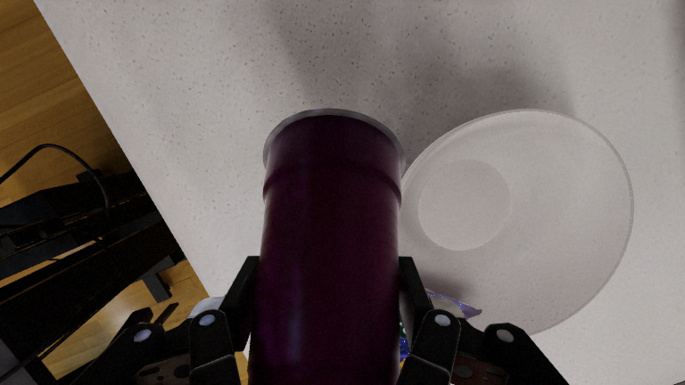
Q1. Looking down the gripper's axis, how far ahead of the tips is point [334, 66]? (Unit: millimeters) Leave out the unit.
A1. 181

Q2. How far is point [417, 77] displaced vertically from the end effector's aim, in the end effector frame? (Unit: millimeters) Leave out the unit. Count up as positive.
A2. 94

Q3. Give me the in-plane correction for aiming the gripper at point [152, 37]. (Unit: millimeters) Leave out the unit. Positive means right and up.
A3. (-174, 130)

